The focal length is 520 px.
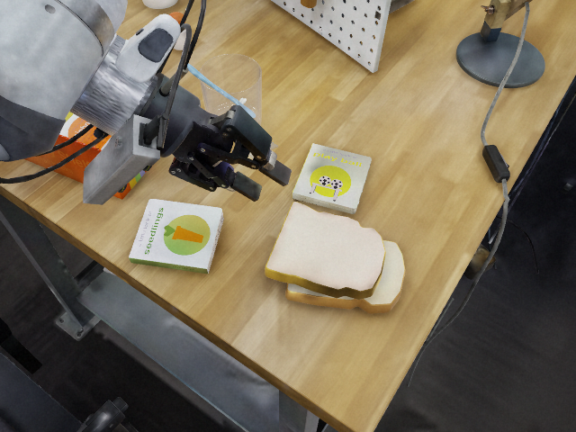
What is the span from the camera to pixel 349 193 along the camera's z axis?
717mm

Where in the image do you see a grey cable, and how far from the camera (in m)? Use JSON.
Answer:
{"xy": [470, 292], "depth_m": 0.836}

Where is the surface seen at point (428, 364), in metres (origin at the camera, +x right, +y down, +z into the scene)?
(0.365, 0.383, 1.352)

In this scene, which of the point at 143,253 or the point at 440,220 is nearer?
the point at 143,253

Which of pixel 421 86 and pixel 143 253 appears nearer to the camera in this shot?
pixel 143 253

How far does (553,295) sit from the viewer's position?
147.6cm

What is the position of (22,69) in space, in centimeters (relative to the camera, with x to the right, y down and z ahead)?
(-18.0, -9.9, 35.4)

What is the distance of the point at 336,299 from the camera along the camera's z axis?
0.611m

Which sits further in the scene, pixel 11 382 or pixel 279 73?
pixel 279 73

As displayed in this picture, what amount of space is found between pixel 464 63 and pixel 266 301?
1.836ft

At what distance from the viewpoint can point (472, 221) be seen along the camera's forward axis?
706 mm

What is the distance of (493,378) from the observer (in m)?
1.331

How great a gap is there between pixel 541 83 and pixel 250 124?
1.967 ft

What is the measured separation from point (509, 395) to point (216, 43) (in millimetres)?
1085

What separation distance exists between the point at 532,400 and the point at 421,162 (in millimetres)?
859

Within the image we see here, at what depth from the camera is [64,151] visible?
2.254ft

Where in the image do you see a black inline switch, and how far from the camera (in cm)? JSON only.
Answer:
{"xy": [493, 160], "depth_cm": 74.8}

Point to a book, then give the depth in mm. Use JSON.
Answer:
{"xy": [328, 184], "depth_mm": 725}

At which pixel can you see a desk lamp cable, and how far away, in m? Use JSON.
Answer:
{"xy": [498, 93], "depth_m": 0.828}

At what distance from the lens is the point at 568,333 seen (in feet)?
4.619

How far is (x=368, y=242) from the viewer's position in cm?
63.6
